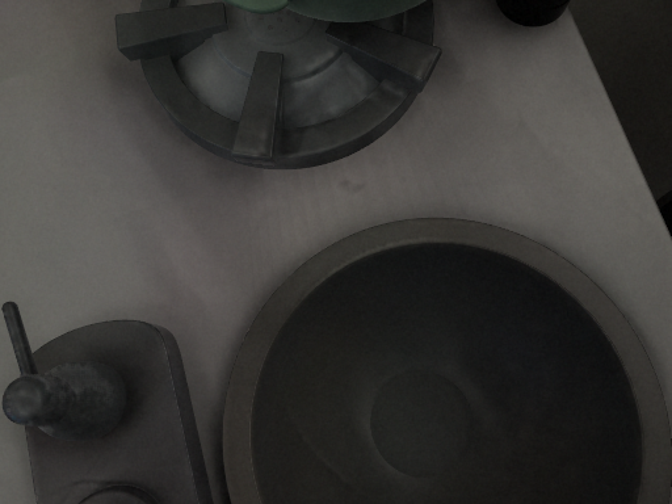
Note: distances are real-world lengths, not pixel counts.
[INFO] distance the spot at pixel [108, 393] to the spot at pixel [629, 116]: 124.4 cm
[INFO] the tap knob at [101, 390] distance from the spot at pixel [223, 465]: 5.3 cm
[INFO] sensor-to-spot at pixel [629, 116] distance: 120.2 cm
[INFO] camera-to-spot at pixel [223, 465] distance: 22.0 cm
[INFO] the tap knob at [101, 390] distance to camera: 20.0 cm
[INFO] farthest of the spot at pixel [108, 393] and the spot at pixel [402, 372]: The spot at pixel [402, 372]
